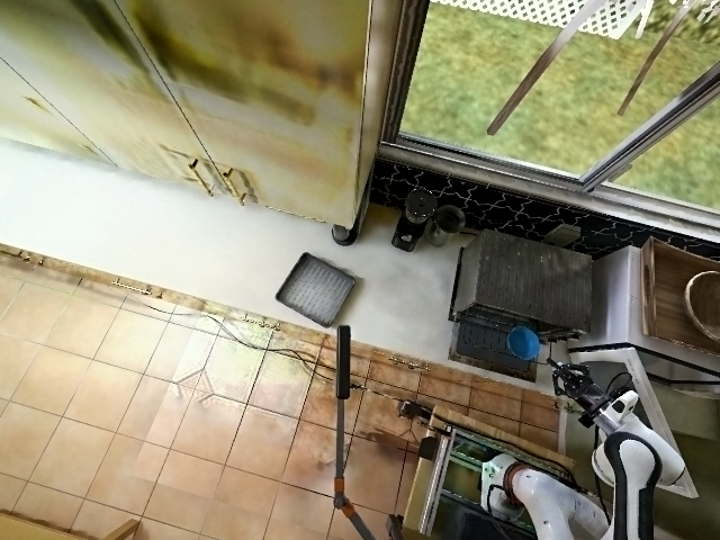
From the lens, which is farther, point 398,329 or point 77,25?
point 398,329

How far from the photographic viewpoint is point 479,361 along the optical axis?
1.206 meters

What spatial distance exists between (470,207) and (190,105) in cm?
106.8

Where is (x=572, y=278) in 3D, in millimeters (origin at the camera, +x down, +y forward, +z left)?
(31, 1135, -780)

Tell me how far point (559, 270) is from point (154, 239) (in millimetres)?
1667

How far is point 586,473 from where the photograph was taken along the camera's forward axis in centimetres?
179.0

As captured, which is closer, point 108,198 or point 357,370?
point 108,198

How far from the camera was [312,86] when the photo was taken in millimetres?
504

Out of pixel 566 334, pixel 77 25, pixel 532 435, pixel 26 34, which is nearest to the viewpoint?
pixel 77 25

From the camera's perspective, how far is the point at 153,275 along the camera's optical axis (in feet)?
4.308

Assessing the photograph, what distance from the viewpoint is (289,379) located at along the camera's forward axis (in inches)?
81.79

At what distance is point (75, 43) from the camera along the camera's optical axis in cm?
54.8

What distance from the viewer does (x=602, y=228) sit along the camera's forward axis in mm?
1221

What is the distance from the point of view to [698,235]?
1134 millimetres

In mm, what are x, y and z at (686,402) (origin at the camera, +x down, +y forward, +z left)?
(542, 1266, -1341)

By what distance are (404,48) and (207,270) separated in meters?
1.101

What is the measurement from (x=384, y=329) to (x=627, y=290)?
34.64 inches
